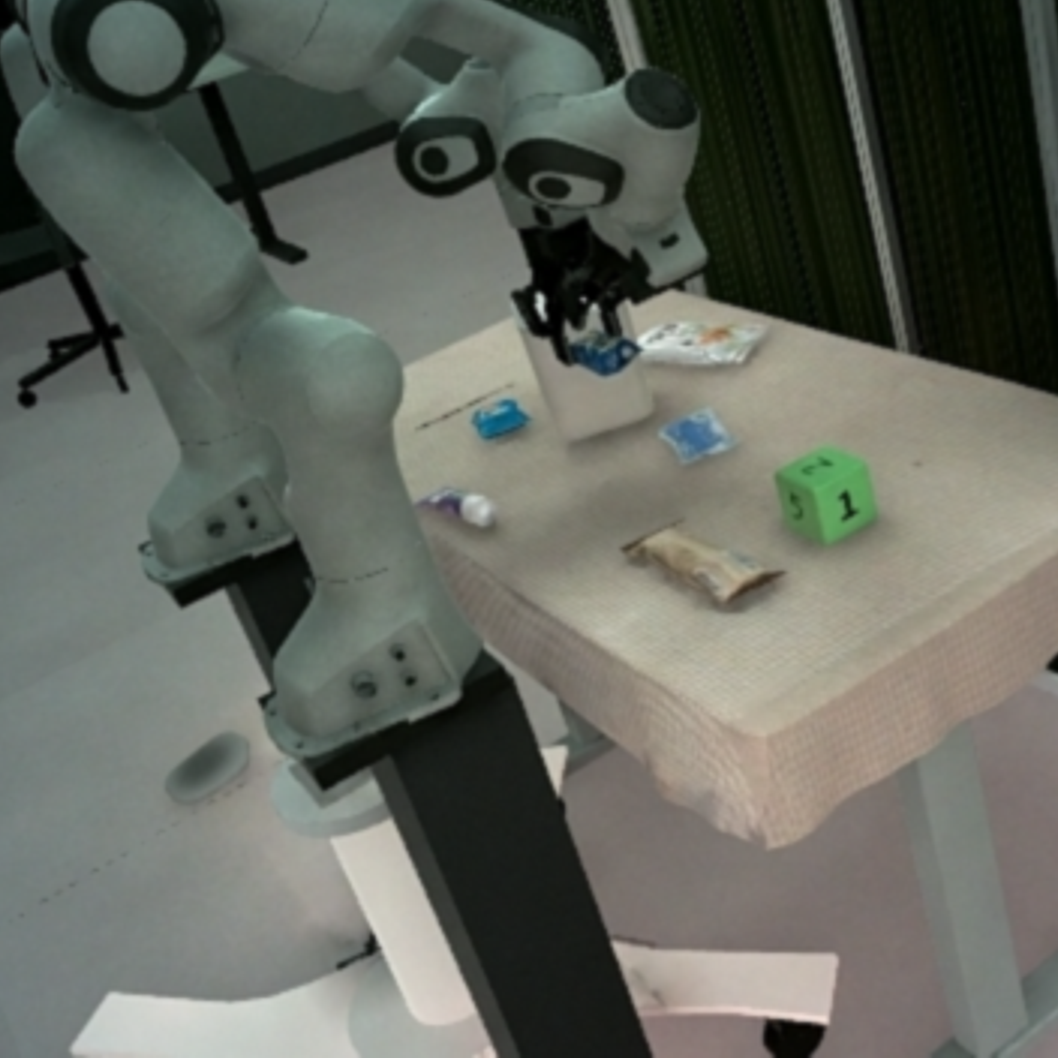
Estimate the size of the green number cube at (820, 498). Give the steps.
Real span ≈ 10.2 cm
Opposite edges: (784, 516), (868, 475)
Apparent span = √((868 - 784)² + (516 - 475)²) = 93 px
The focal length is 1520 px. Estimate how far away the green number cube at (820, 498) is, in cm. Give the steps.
Distance from the camera = focal length × real span / apparent span = 1520 × 10.2 / 93 = 166.7 cm
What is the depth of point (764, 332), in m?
2.11
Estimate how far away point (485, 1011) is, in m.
1.73
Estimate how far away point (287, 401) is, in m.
1.28
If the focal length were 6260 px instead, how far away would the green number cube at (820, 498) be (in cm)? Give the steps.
Distance from the camera = focal length × real span / apparent span = 6260 × 10.2 / 93 = 686.6 cm
